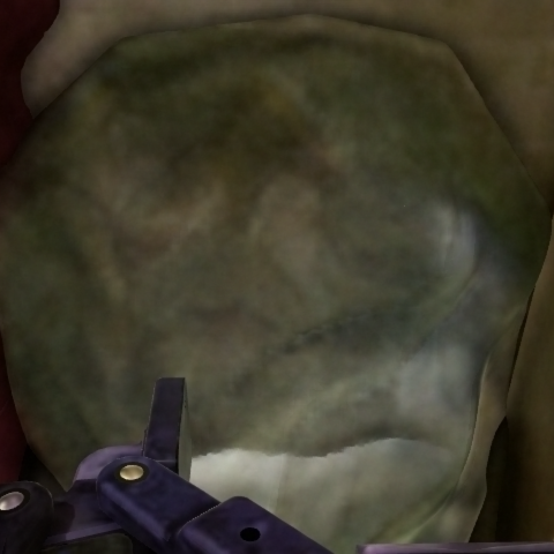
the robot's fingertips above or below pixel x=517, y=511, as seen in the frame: above
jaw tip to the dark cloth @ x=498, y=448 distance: 14.7 cm
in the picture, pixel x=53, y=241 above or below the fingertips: above
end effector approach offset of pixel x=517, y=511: 10.2 cm
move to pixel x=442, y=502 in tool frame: 4.1 cm right / 7.2 cm down / 5.4 cm forward
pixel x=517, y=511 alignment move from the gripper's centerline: 9.2 cm right / 11.1 cm down
